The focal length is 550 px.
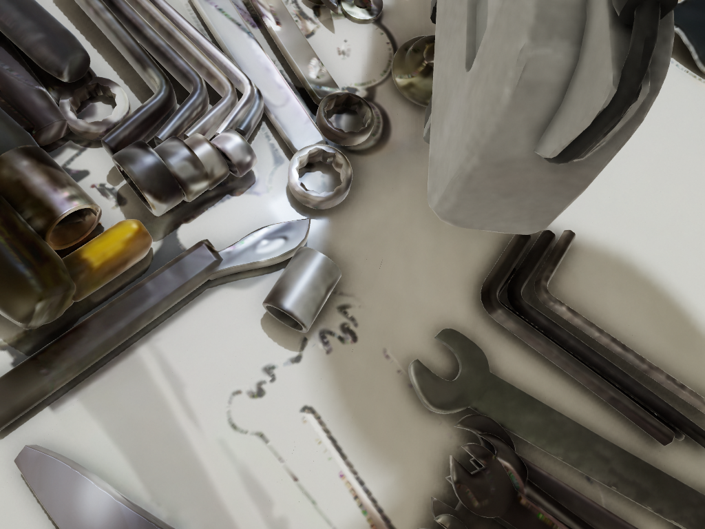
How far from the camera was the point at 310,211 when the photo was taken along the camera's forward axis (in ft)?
0.761

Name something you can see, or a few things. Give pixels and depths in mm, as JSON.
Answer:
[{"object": "thin dark spanner", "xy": [558, 510], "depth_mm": 201}, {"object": "hex key", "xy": [518, 286], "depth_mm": 227}, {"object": "grey open spanner", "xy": [491, 399], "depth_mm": 213}, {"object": "long dark metal bar", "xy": [80, 353], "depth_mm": 194}]

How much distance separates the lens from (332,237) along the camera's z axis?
0.230 m

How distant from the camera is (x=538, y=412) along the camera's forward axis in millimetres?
214

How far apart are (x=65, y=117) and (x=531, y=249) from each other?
0.200 meters

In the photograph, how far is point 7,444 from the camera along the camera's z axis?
0.625 feet

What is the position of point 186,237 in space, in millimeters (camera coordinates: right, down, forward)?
(-67, -11, 221)

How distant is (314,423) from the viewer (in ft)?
0.676

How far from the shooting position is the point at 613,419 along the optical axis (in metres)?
0.222

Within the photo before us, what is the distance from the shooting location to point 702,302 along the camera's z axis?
9.58 inches

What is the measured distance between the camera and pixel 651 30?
0.094 metres

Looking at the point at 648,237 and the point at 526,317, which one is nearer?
the point at 526,317

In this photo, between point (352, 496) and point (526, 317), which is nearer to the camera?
point (352, 496)

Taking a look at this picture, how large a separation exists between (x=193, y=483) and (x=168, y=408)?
2.8 cm

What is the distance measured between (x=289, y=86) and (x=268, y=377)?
126mm

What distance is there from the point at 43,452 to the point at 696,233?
28.2 cm

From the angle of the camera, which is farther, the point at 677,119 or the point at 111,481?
the point at 677,119

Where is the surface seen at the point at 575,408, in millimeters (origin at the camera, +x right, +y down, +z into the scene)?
(90, 58, 221)
